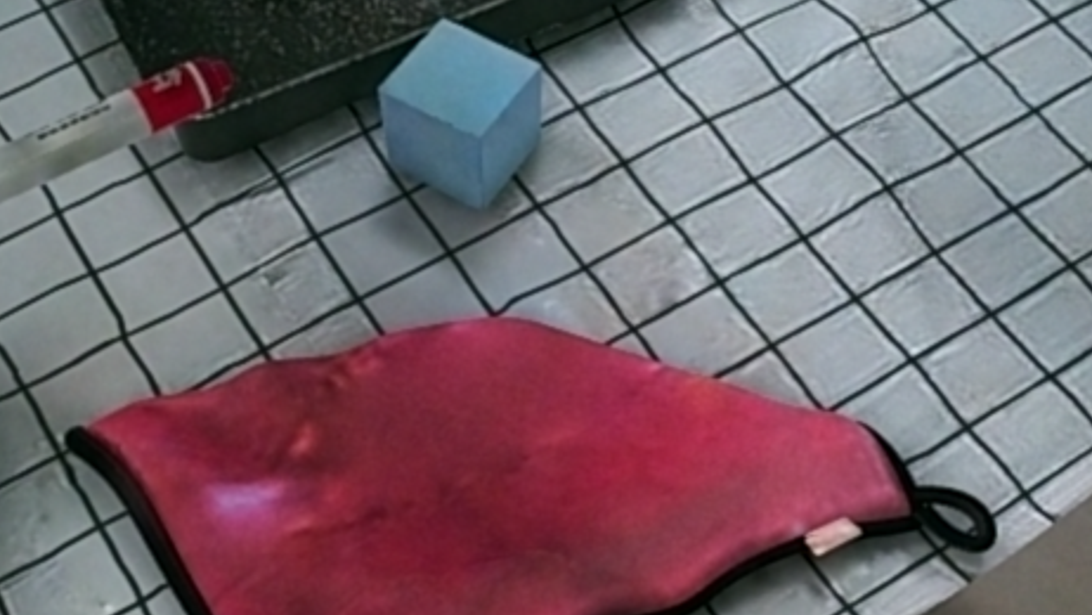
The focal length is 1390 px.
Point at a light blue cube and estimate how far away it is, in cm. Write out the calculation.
Location: (469, 114)
Opposite edges: (425, 182), (494, 42)
Size in the image = sqrt((494 - 425)^2 + (182 - 42)^2) = 156 px
Physical size: about 6.9 cm
Distance = focal length * physical size / size in the image = 1390 * 6.9 / 156 = 61.5 cm
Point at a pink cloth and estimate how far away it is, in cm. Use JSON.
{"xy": [495, 455], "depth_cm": 57.3}
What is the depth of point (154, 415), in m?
0.564
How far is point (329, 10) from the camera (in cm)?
68.2
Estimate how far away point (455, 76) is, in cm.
60.8
